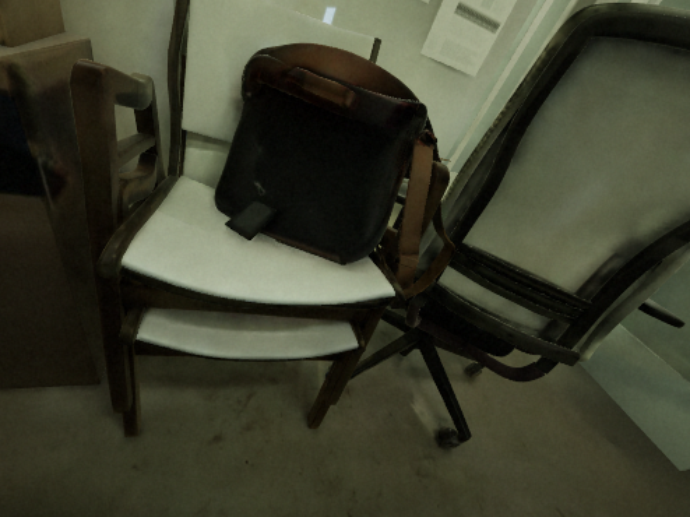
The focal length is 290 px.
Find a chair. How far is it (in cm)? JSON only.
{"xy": [210, 257], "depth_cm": 46.3}
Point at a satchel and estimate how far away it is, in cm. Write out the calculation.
Location: (341, 154)
Opposite edges: (314, 255), (383, 68)
Size in the image = sqrt((383 - 314)^2 + (255 - 68)^2) = 199 px
Real size: about 34.8 cm
Depth = focal length * real size / size in the image = 290 * 34.8 / 199 = 50.7 cm
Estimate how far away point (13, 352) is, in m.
0.657
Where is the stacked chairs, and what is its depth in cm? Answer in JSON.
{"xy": [305, 338], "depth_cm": 60.1}
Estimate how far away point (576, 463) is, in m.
1.068
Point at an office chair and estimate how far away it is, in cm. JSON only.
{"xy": [598, 141], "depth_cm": 51.3}
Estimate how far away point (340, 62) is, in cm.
51.8
